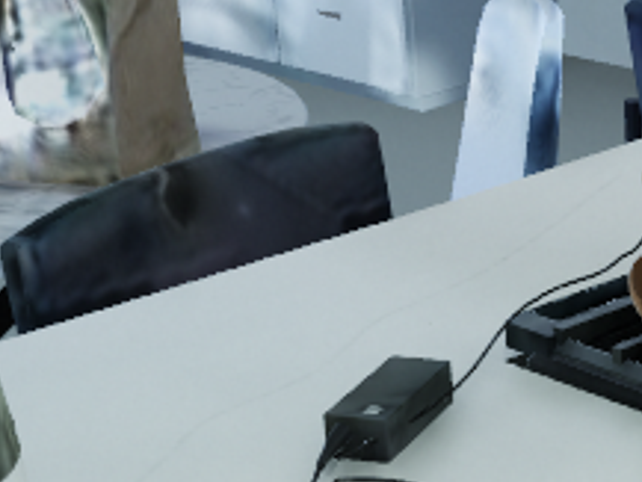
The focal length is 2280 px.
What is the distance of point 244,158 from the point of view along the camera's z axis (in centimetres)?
213.2

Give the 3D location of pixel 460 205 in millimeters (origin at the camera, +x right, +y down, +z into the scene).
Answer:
(123, -32, 2015)

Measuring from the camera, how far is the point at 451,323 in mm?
1733

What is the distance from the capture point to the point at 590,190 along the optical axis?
6.630 ft

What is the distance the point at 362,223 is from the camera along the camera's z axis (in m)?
2.209

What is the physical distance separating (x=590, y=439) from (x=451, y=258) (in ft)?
1.319

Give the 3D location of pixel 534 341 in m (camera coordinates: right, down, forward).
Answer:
(0.153, 0.072, 1.625)

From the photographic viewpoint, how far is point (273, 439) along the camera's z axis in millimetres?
1553

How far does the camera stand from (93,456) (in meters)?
1.554

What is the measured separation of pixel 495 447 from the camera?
59.13 inches

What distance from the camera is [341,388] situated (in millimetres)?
1628

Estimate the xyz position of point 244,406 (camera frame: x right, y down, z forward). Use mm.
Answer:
(-54, 117, 1614)

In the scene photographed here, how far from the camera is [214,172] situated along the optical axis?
2114 mm
